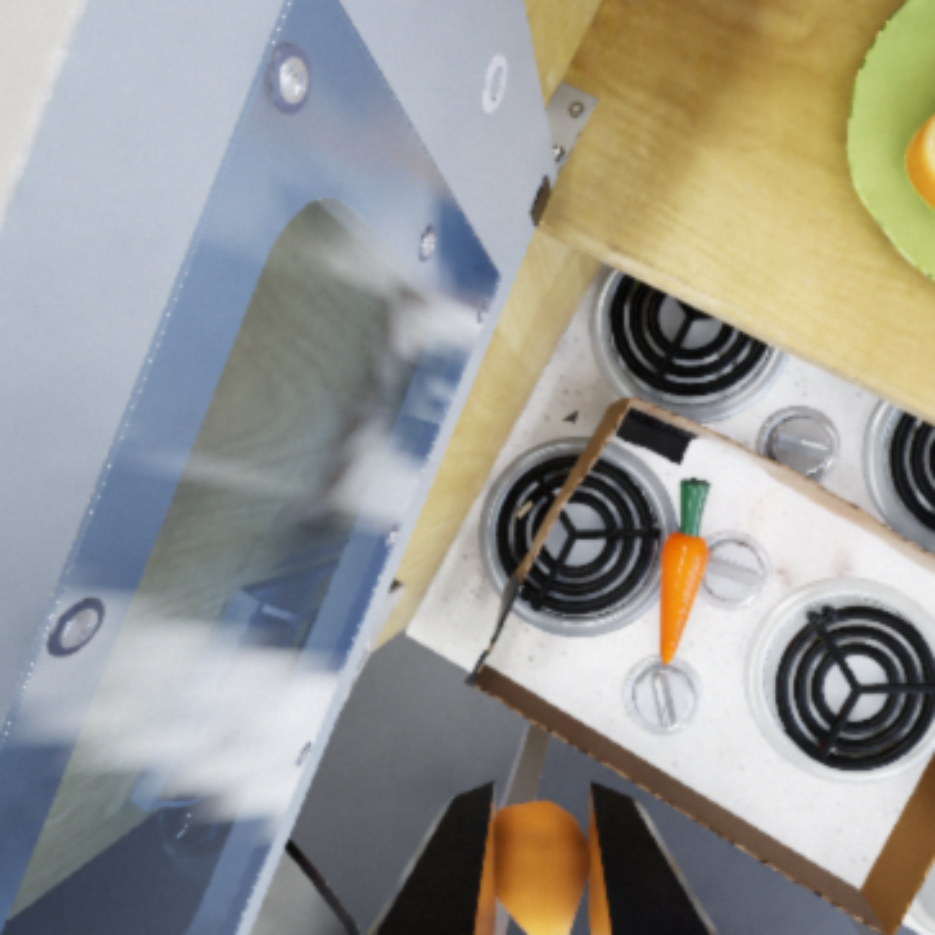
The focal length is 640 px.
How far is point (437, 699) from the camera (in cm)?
108.4
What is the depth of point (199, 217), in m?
0.071
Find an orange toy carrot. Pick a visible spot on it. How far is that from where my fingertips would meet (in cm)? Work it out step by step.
Where the fingertips would meet: pixel (542, 844), depth ≈ 11.7 cm
Orange toy carrot: pixel (679, 550), depth ≈ 41.1 cm
Forward = object depth − fingertip depth = 41.1 − 11.7 = 29.4 cm
Right of the fingertips ≈ 8.8 cm
Down from the fingertips ≈ -1.2 cm
Distance = √(forward² + right² + down²) = √(29.4² + 8.8² + (-1.2)²) = 30.7 cm
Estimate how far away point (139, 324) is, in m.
0.069
